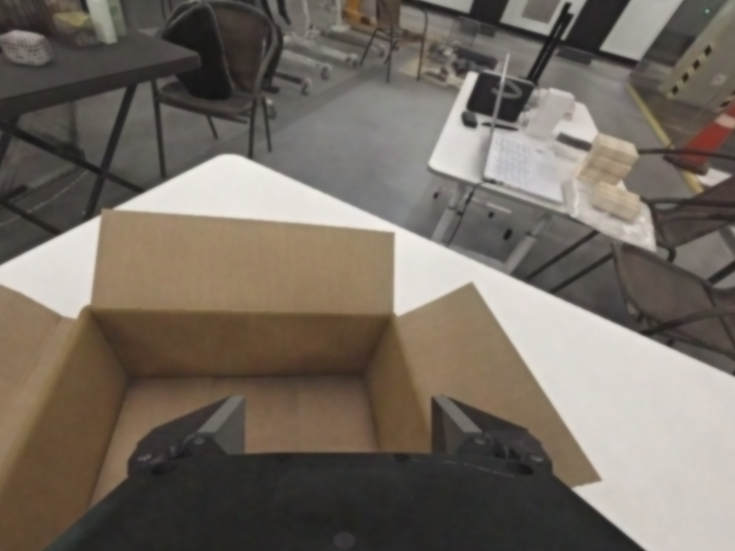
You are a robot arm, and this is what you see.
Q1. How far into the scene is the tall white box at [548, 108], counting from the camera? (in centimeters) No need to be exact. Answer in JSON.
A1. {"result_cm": 121}

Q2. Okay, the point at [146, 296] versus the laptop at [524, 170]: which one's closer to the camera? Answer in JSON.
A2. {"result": "point at [146, 296]"}

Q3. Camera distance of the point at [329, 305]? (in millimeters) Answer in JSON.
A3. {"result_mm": 252}

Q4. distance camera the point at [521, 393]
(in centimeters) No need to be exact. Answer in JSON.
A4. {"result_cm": 19}

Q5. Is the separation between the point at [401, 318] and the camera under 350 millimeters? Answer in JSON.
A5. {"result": true}

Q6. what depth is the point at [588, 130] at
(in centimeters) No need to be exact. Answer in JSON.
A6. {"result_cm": 148}

